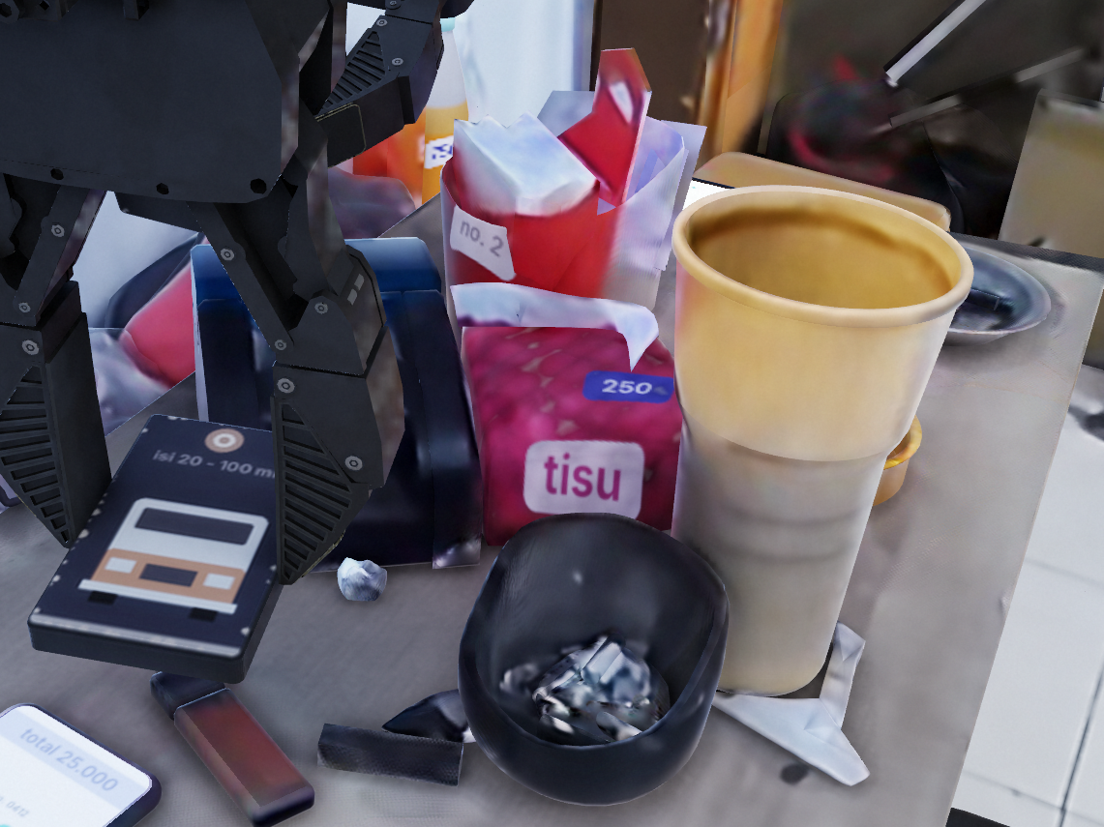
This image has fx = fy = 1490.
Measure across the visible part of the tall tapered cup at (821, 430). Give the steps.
Real size: about 18.0 cm
Opposite edges: (821, 669), (822, 188)
Size in pixels = sqrt((822 - 821)^2 + (669 - 188)^2) = 481 px
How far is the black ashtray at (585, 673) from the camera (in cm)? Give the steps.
Real size: about 10.4 cm
Opposite edges: (540, 794), (642, 522)
Size in pixels = sqrt((642 - 540)^2 + (794 - 522)^2) = 290 px
Depth = focal length * real size / size in pixels = 1490 * 10.4 / 290 = 53.4 cm
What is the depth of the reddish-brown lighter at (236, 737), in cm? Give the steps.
Real size: about 2.3 cm
Opposite edges: (204, 763), (257, 721)
Size in pixels = sqrt((257 - 204)^2 + (763 - 721)^2) = 68 px
Depth = focal length * real size / size in pixels = 1490 * 2.3 / 68 = 50.4 cm
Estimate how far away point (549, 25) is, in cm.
181.1
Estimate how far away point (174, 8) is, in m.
0.302
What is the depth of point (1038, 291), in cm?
83.7
